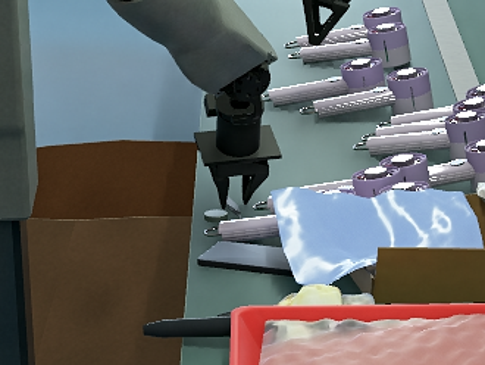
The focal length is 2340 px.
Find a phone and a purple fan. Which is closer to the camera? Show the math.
Phone: pixel (219, 252), depth ≈ 289.1 cm
Purple fan: pixel (393, 55), depth ≈ 374.6 cm
Compare the depths: 289.1 < 374.6
Answer: phone
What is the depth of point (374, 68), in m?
3.525
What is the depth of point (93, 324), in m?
3.976
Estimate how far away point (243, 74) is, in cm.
289.5
